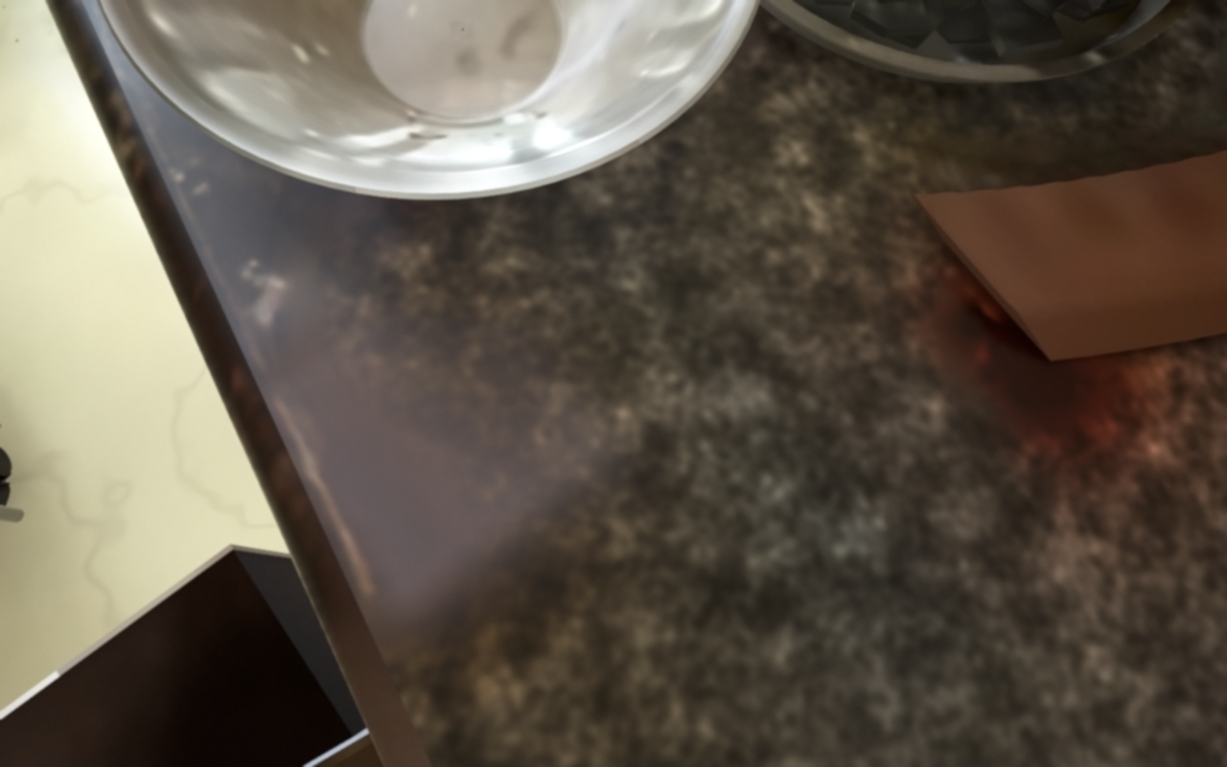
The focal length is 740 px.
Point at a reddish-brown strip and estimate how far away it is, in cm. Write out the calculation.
Pixel: (1113, 269)
Endpoints: (1071, 181), (1096, 354)
Size in pixels = sqrt((1096 - 1071)^2 + (354 - 181)^2) = 175 px
True size ≈ 7.7 cm
Depth = focal length * true size / size in pixels = 740 * 7.7 / 175 = 32.6 cm
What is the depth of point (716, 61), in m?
0.26
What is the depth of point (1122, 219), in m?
0.32
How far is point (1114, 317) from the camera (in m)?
0.31
